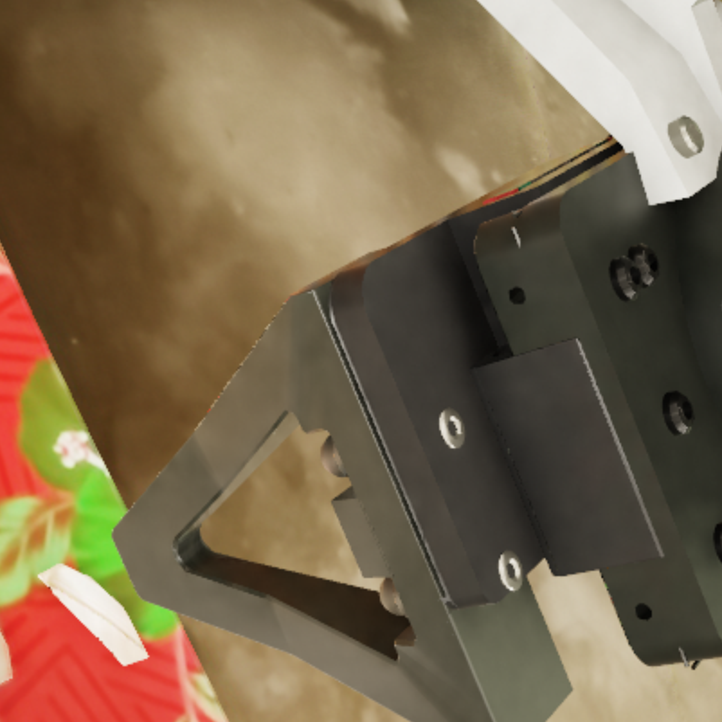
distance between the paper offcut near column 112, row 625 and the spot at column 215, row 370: 575 millimetres
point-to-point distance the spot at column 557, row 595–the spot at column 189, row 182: 406 millimetres
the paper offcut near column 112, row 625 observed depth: 484 millimetres
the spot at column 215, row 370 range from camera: 1054 millimetres
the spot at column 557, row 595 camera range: 1202 millimetres
